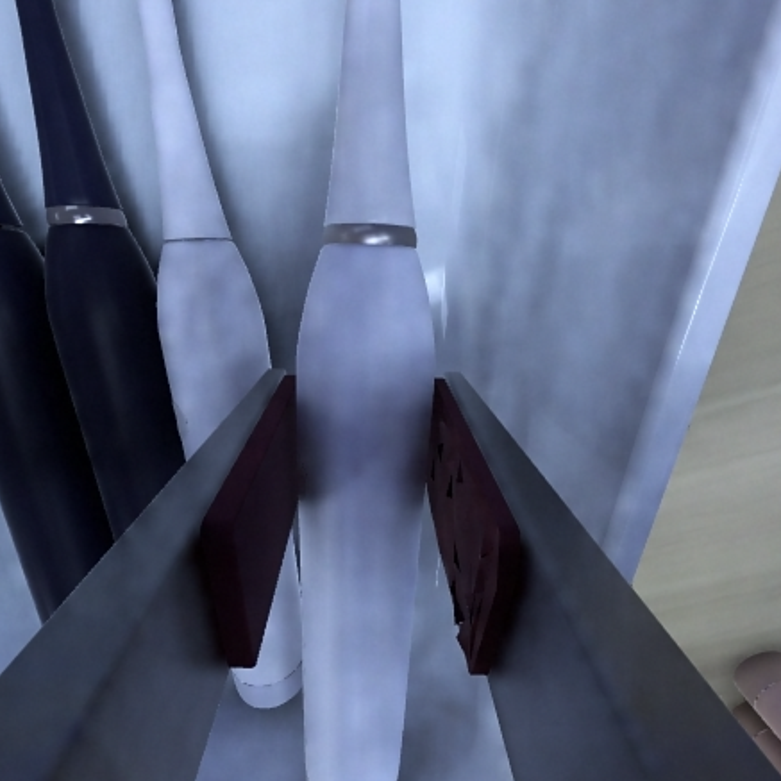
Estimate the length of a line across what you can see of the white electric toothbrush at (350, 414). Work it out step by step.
Actual span ≈ 2.2 cm
Opposite edges: (297, 414), (432, 414)
Apparent span = 432 - 297 = 135 px
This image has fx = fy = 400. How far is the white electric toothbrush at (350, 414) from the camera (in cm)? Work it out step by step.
Depth = focal length × actual span / apparent span = 400 × 2.2 / 135 = 6.5 cm
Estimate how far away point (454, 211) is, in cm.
9.6
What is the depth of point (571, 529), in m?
0.036
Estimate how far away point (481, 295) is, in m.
0.099
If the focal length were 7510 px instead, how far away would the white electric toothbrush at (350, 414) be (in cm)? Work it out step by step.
Depth = focal length × actual span / apparent span = 7510 × 2.2 / 135 = 122.4 cm
